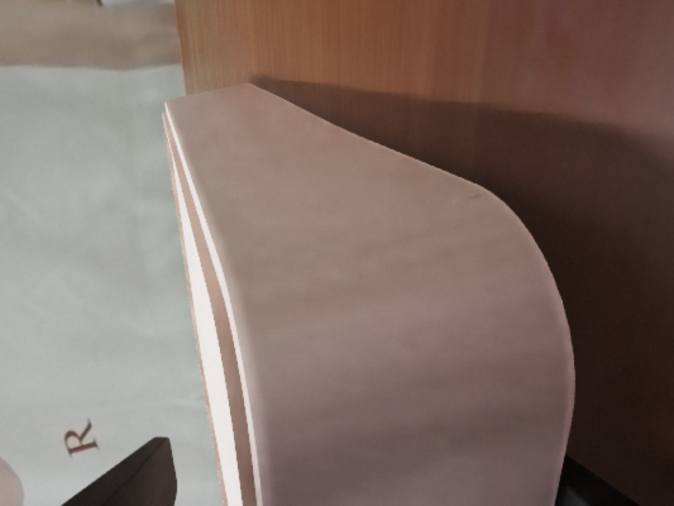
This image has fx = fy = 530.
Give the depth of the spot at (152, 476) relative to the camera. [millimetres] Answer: I'd estimate 96 millimetres.
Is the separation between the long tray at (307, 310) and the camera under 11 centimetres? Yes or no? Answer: yes
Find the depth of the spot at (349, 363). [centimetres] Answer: Estimated at 6.7 centimetres.
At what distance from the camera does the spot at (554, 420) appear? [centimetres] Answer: Around 7.2 centimetres.
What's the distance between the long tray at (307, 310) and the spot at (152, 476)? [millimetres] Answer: About 52 millimetres, straight-line.
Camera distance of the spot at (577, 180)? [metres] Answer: 0.101 metres, roughly.
